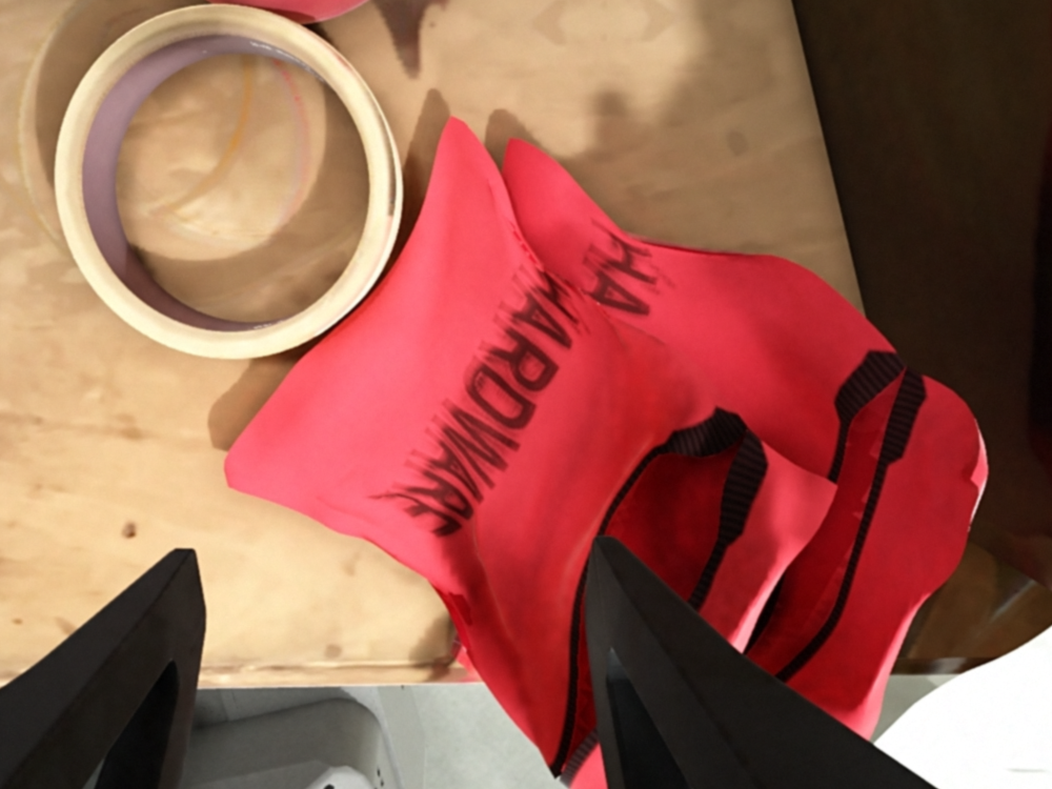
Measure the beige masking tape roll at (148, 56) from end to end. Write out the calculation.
Real size ≈ 9.4 cm
Edges: (101, 56), (352, 307)
Size in pixels = √((352 - 101)² + (307 - 56)²) = 355 px
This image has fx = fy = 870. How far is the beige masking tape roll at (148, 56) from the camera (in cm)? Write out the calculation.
Depth = focal length · real size / size in pixels = 870 · 9.4 / 355 = 23.0 cm
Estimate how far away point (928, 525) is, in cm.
18.3
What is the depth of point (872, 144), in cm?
22.9
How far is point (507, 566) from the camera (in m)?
0.242
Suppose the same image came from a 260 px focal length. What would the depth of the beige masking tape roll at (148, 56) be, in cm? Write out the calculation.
Depth = focal length · real size / size in pixels = 260 · 9.4 / 355 = 6.9 cm
